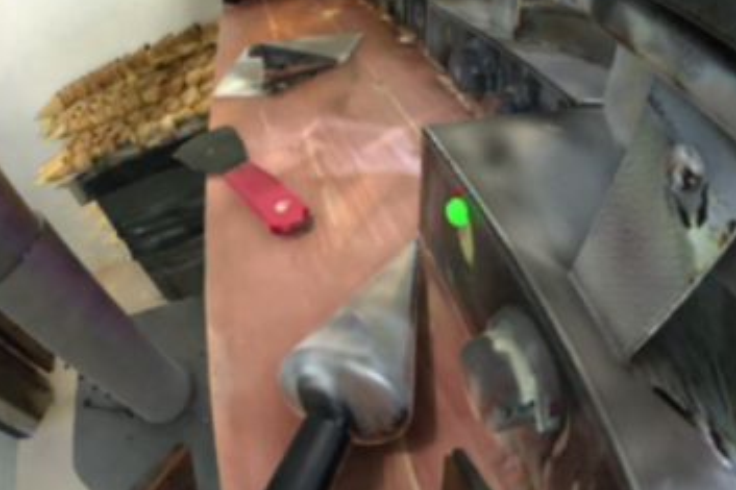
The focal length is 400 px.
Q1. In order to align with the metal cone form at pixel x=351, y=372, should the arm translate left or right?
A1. right

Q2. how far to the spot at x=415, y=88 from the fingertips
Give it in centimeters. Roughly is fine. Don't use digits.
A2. forty-two centimetres

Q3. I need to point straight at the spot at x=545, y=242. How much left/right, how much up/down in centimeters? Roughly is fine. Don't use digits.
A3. nine centimetres to the right and eight centimetres up

